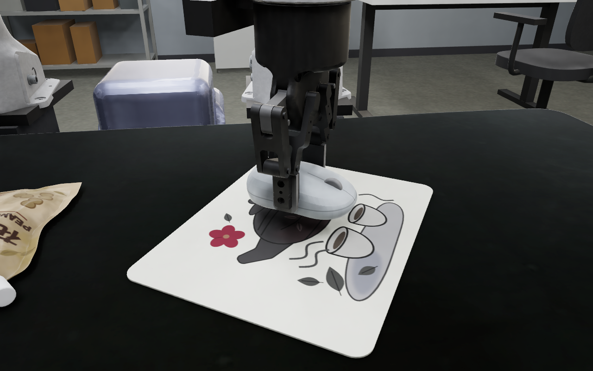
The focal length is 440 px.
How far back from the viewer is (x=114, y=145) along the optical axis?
59.9cm

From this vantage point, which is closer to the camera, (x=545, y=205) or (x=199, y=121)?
(x=545, y=205)

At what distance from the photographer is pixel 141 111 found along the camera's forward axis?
79.0cm

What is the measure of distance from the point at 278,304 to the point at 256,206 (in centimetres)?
14.5

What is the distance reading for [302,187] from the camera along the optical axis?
1.266 feet

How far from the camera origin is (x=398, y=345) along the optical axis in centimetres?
29.9

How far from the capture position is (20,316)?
0.321m

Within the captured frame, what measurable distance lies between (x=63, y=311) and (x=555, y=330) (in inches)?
13.93

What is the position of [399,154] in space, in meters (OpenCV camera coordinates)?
(0.135, -0.041, 0.578)

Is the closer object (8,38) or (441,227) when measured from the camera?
(441,227)

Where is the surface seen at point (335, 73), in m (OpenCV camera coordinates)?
(0.036, -0.105, 0.412)

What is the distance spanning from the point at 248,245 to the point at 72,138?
374 mm

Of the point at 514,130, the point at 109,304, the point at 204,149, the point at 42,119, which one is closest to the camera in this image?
the point at 109,304

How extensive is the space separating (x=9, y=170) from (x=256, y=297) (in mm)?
384

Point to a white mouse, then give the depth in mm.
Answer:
[339,200], 387 mm

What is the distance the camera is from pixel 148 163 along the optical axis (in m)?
0.549

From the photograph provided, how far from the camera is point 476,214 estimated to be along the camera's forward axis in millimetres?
446

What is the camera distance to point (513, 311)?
12.87 inches
